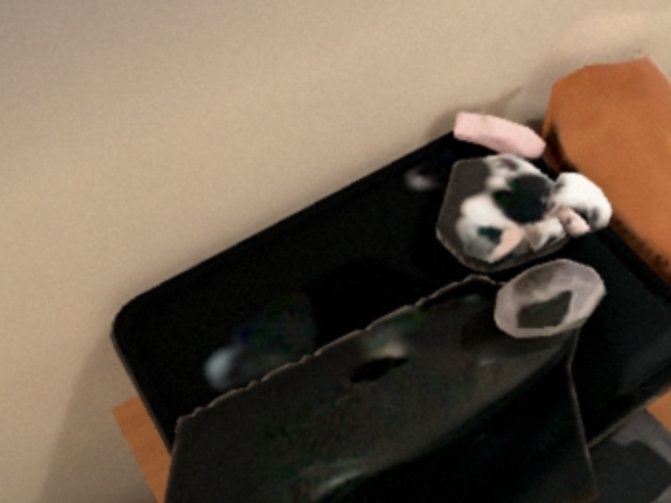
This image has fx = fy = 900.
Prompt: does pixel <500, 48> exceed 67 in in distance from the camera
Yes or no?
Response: no

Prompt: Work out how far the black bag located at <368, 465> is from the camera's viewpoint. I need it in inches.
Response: 21

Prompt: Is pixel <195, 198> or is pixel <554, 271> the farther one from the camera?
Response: pixel <195, 198>

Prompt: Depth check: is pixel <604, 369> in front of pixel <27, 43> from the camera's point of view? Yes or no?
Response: no

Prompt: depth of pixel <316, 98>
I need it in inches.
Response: 25

